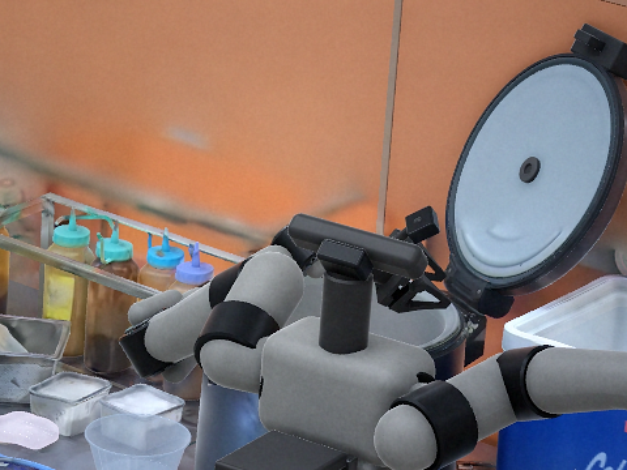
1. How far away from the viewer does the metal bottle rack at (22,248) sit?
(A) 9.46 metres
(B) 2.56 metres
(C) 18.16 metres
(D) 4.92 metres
(D)
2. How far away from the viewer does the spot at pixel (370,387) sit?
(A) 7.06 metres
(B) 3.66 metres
(B)
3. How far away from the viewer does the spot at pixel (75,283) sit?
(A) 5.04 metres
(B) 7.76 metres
(A)
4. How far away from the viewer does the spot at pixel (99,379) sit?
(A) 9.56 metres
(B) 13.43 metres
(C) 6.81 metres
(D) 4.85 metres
(D)
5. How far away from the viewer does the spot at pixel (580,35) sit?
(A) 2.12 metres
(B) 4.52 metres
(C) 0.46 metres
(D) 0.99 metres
(B)
